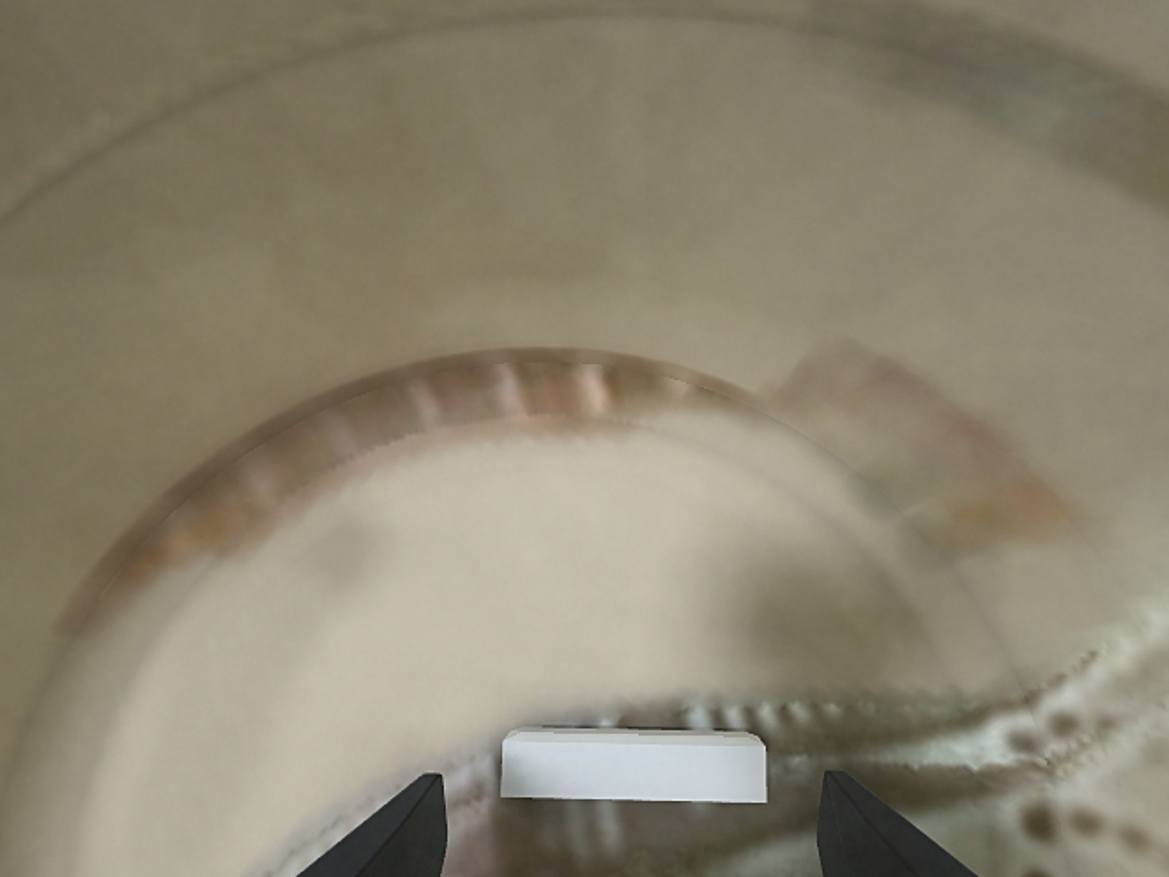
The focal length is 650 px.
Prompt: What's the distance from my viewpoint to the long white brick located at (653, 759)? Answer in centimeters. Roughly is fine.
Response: 12

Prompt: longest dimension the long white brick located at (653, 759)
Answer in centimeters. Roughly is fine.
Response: 5

